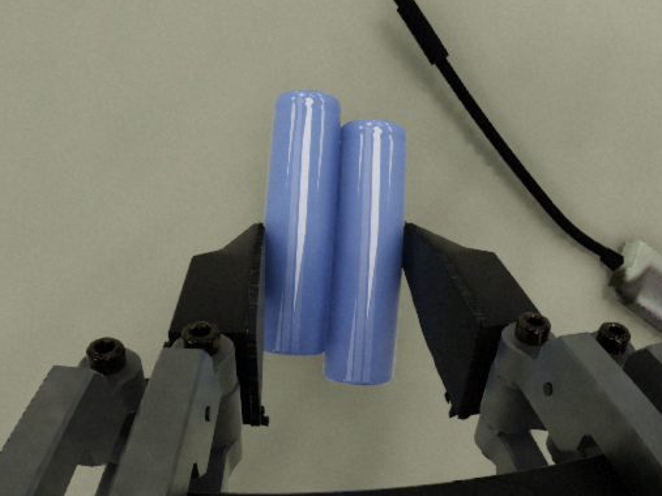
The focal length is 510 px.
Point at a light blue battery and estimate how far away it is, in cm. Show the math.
Position in the image: (300, 174)
Edge pixels: (290, 354), (307, 88)
Apparent size = sqrt((307 - 290)^2 + (354 - 88)^2) = 267 px
Real size ≈ 6.4 cm
Depth = focal length * real size / apparent size = 510 * 6.4 / 267 = 12.2 cm
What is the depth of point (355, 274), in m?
0.119
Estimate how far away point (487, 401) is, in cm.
7.3
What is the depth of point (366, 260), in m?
0.119
